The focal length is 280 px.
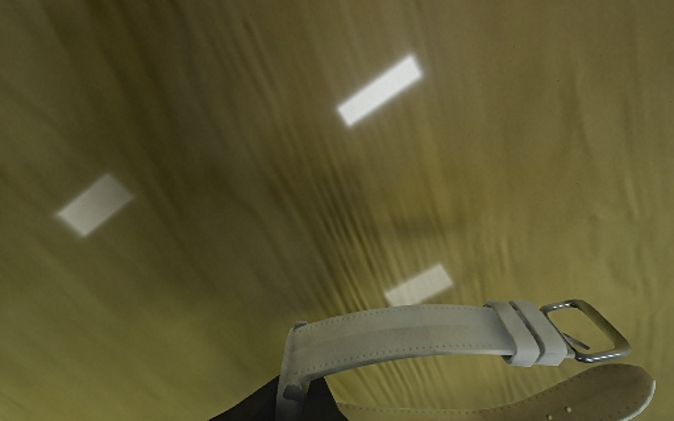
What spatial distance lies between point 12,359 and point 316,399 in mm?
206

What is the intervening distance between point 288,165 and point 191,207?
0.048 meters

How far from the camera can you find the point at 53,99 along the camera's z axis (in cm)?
10.7

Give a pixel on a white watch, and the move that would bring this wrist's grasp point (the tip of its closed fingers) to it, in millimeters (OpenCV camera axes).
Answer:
(487, 322), offset (51, -31, -20)

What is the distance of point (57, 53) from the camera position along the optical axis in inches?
3.96

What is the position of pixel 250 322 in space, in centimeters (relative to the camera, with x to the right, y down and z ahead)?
(-4.7, 6.1, 15.2)

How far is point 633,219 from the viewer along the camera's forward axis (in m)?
0.131

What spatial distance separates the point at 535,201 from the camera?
12.7 centimetres

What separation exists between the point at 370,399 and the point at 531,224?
0.464 feet

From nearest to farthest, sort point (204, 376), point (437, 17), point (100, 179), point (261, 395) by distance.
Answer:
1. point (261, 395)
2. point (437, 17)
3. point (100, 179)
4. point (204, 376)

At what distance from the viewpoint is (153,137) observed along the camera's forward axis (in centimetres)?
11.3

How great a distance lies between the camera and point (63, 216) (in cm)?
12.6

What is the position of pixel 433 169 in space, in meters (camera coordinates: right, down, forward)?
(0.041, -0.018, 0.120)

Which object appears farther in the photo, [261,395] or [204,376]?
[204,376]

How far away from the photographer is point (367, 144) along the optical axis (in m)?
0.115

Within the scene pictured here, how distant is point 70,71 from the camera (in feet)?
0.338

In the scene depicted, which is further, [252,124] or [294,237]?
[294,237]

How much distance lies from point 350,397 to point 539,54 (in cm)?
20.2
